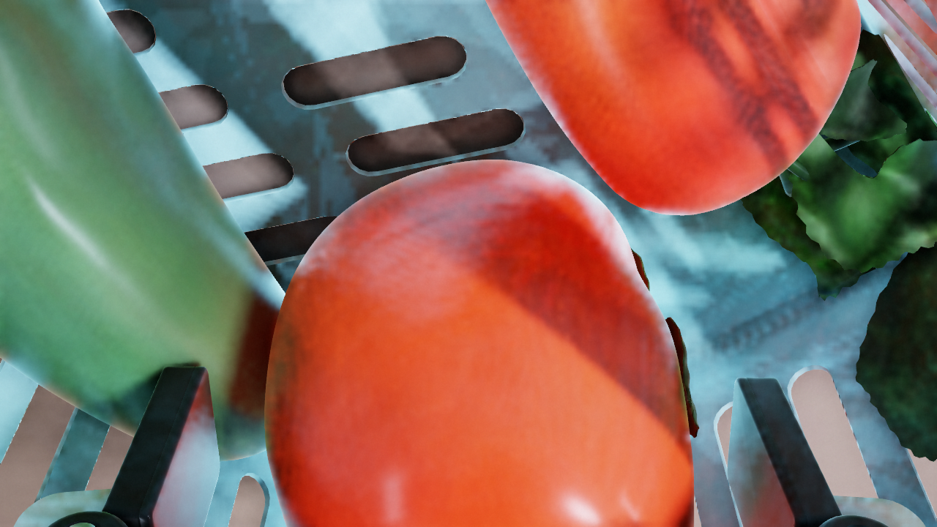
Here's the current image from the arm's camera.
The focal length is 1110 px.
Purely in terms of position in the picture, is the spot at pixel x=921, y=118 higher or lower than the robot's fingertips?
In the picture, the spot at pixel x=921, y=118 appears higher than the robot's fingertips.

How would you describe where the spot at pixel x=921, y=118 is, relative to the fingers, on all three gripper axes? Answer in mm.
Travel 77 mm right, 46 mm up and 12 mm forward.

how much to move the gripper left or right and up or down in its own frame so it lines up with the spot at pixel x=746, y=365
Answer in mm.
To center the spot at pixel x=746, y=365 on the tool axis, the gripper moves 57 mm right and 14 mm down.

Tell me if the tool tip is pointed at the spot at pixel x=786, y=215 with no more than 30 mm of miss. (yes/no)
no

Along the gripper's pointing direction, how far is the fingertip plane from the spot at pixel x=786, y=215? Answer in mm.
Something like 16 mm.

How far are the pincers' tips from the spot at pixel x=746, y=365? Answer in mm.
Around 66 mm to the spot at pixel x=746, y=365.

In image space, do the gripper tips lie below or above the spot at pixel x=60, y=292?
The gripper tips appear below the spot at pixel x=60, y=292 in the image.

